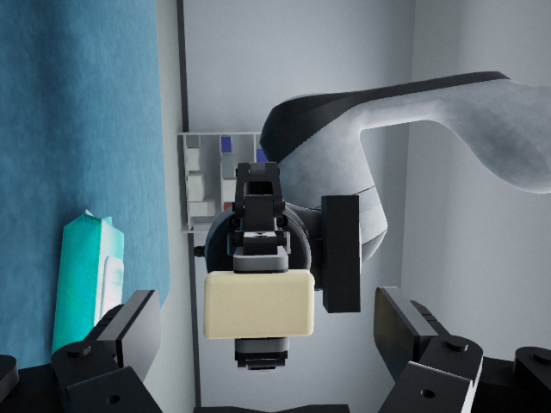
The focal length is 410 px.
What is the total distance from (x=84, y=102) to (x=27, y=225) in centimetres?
19.1

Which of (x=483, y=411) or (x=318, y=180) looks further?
(x=318, y=180)

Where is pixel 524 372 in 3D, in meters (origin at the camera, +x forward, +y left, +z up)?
(0.093, -0.057, -0.038)

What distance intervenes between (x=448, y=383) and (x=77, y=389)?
70 mm

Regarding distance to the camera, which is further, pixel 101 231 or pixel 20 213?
pixel 101 231

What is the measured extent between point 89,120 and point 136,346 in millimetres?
453

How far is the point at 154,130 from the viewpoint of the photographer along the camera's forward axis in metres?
0.836

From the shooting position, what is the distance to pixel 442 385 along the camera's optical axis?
0.255 ft

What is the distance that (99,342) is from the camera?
0.103m

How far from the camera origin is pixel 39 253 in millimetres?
382

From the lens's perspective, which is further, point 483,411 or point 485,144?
point 485,144

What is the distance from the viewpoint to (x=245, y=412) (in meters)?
0.081

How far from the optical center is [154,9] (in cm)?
85.3

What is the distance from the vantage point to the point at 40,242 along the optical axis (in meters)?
0.384

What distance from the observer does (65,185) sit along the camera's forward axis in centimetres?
43.8

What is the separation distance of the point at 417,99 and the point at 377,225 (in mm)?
130

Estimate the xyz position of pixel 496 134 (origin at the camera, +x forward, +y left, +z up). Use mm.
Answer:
(399, -215, 70)

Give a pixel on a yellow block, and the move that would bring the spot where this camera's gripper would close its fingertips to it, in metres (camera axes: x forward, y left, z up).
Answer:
(229, 295), offset (0.007, 0.015, 0.004)
